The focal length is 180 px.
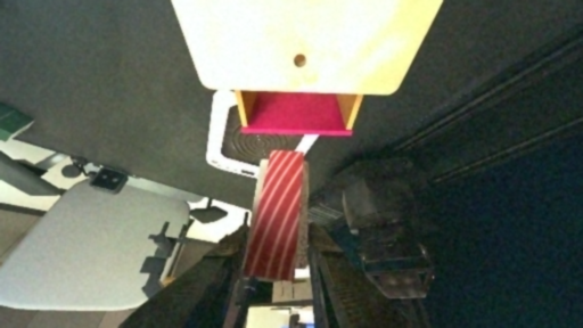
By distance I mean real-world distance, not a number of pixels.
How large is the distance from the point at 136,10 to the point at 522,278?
2.161 feet

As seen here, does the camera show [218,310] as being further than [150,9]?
No

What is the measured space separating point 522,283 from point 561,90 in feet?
0.997

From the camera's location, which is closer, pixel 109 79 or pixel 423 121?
pixel 109 79

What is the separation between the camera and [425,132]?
298mm

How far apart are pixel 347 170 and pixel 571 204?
0.342 metres

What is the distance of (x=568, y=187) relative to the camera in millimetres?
288

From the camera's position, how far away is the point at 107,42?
0.680 ft

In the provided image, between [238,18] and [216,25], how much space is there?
14mm

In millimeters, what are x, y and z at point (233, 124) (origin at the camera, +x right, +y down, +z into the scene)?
(-83, -57, 254)

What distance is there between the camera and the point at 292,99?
0.705 feet

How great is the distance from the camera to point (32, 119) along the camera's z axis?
0.947ft

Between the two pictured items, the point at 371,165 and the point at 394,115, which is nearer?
the point at 394,115

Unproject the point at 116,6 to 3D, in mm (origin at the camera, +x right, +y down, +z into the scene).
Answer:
(-181, -163, 182)

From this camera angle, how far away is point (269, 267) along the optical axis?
8.8 cm

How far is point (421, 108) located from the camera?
270 millimetres

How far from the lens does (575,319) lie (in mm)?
244
